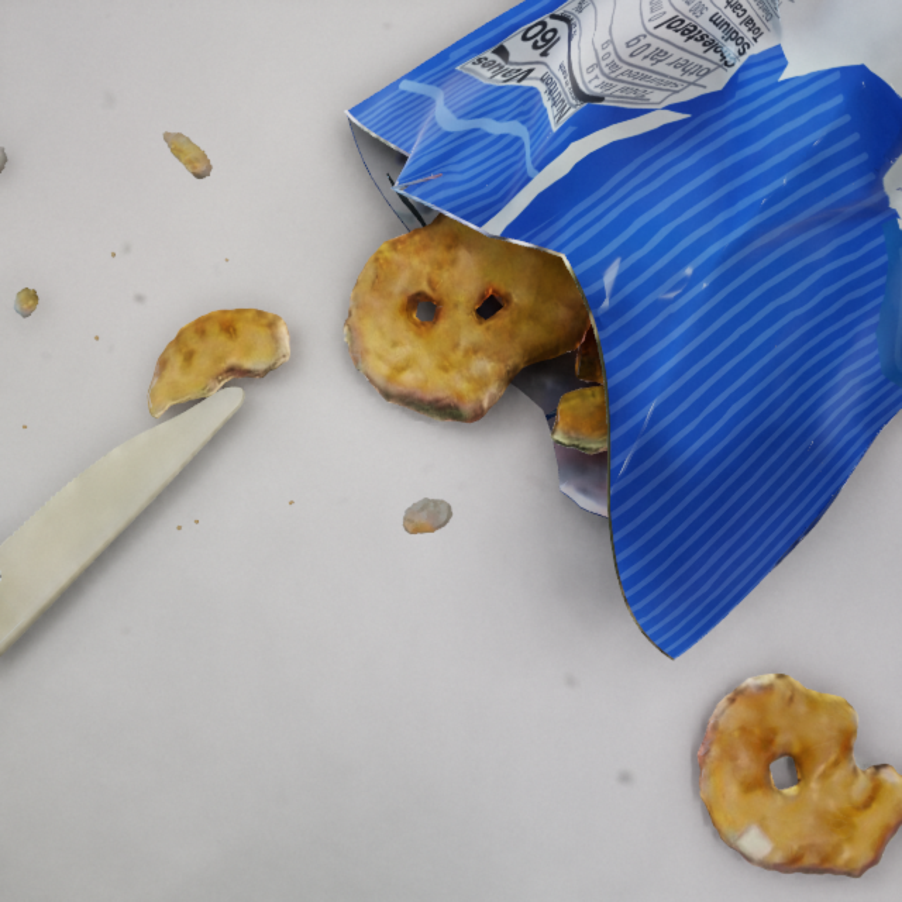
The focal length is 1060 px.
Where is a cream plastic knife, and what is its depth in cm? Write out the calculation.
Location: (37, 574)
Edges: (75, 477), (126, 526)
Size in the image = sqrt((126 - 75)**2 + (526 - 477)**2) = 71 px
Physical size ~ 1.6 cm
Distance = focal length * physical size / size in the image = 1060 * 1.6 / 71 = 23.9 cm
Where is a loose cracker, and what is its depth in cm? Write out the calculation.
Location: (854, 812)
Edges: (794, 873), (805, 687)
Size in the image = sqrt((805 - 794)**2 + (873 - 687)**2) = 186 px
Physical size ~ 3.6 cm
Distance = focal length * physical size / size in the image = 1060 * 3.6 / 186 = 20.5 cm
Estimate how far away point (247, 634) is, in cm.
22.4
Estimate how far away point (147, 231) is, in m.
0.240
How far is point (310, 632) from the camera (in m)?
0.224
